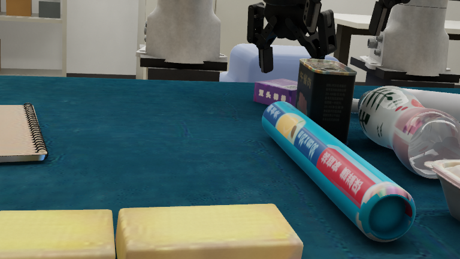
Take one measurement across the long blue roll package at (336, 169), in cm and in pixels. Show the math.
True size ≈ 4.5 cm
Edge pixels: (321, 190), (351, 149)
Size in the image = √((351 − 321)² + (190 − 149)²) = 51 px
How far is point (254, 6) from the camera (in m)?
0.891
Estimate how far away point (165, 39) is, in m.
1.163
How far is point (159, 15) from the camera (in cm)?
116.8
